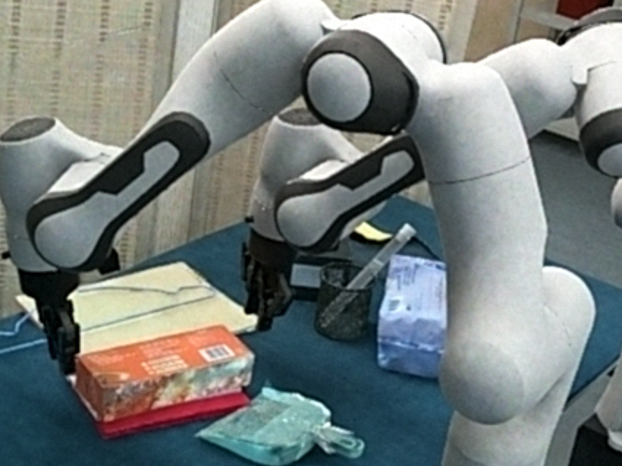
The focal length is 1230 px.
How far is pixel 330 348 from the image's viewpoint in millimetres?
1917

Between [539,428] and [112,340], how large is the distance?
2.424ft

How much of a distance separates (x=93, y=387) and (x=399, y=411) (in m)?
0.438

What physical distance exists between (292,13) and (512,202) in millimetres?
298

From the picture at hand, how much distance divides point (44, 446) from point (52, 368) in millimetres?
183

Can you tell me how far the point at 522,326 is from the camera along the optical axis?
121.5cm

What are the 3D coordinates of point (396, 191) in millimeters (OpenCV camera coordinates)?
(104, -50, 1482)

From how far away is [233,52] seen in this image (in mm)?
1294

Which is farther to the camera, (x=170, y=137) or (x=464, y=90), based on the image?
(x=170, y=137)

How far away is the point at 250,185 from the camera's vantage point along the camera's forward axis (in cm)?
262.8

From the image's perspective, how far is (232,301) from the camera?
6.597ft

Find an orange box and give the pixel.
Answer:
[210,349]

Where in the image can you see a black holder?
(352, 312)

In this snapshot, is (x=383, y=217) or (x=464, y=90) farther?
(x=383, y=217)

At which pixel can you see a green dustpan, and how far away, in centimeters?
(279, 422), 164.4 centimeters

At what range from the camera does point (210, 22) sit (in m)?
2.457

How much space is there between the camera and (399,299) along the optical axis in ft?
6.155

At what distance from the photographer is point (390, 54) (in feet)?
3.927

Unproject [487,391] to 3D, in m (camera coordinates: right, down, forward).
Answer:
(0.173, 0.155, 1.196)
